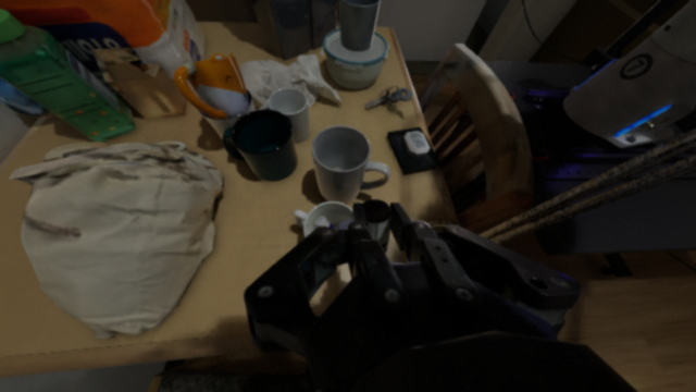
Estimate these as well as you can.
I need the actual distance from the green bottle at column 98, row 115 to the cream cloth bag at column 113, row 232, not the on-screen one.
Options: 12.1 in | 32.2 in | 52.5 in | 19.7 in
12.1 in
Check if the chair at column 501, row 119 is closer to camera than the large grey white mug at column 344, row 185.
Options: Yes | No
No
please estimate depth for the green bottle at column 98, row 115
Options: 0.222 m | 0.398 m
0.398 m
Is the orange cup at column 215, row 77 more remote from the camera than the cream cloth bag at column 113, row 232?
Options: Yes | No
Yes
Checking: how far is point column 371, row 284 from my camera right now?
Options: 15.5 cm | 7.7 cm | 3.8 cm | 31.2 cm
7.7 cm
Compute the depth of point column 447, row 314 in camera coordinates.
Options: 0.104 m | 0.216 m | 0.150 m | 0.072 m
0.072 m
